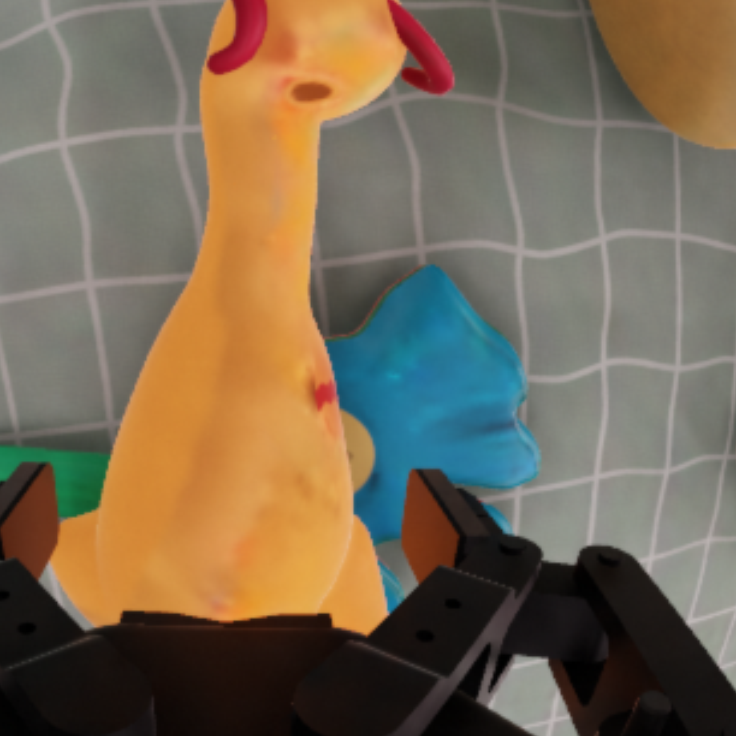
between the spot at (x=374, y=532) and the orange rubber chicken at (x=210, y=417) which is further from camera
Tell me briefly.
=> The spot at (x=374, y=532), I'd say.
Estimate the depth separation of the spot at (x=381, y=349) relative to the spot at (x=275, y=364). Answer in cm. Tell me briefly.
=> Approximately 5.8 centimeters.
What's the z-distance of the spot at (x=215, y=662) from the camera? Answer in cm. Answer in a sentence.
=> That's 7.3 centimeters.
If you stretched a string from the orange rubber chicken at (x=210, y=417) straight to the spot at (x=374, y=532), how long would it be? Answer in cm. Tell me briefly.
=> roughly 9.7 centimeters
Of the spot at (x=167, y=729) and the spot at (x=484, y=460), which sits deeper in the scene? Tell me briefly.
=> Probably the spot at (x=484, y=460).
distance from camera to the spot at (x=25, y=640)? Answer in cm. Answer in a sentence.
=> The camera is 6.2 centimeters from the spot at (x=25, y=640).
